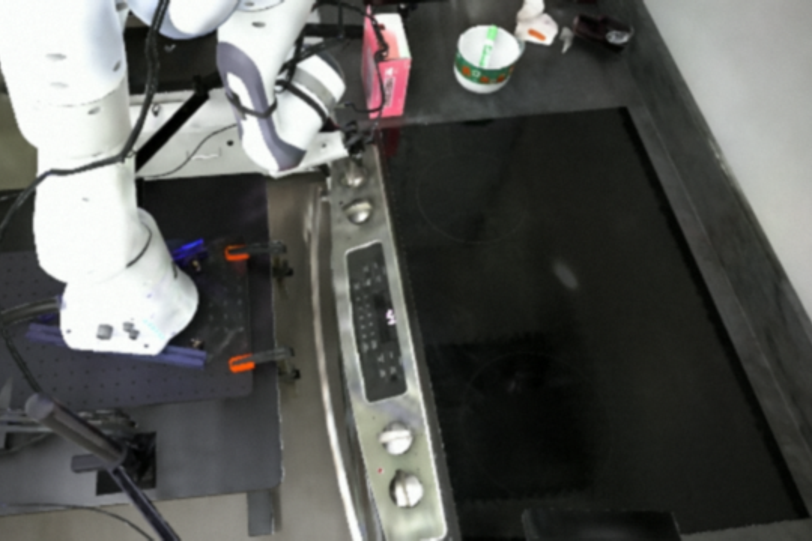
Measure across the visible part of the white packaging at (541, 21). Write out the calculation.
Real size ≈ 9.0 cm
Edges: (516, 17), (556, 24)
Size in pixels = √((556 - 516)² + (24 - 17)²) = 41 px
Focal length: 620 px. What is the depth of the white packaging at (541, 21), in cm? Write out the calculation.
Depth = focal length × real size / size in pixels = 620 × 9.0 / 41 = 136.1 cm
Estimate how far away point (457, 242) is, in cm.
111.0
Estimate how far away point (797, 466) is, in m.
0.936
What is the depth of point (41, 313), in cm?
100.3
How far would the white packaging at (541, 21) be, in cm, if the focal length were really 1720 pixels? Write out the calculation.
Depth = focal length × real size / size in pixels = 1720 × 9.0 / 41 = 377.6 cm
